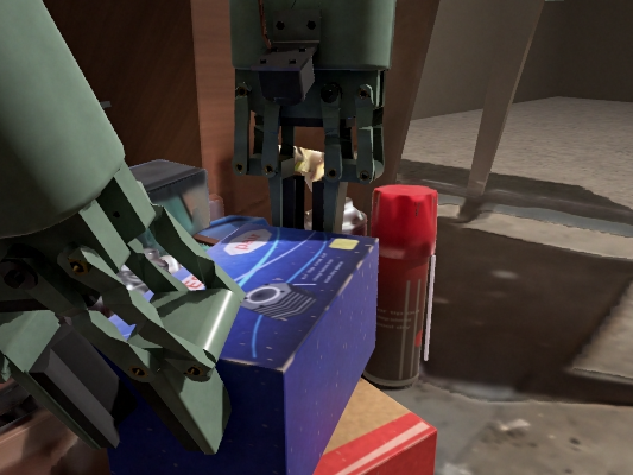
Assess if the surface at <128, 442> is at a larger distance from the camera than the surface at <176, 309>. Yep.
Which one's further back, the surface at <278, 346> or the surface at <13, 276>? The surface at <278, 346>.
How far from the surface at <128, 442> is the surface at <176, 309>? 0.103 metres.
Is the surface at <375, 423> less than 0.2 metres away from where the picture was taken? Nope.
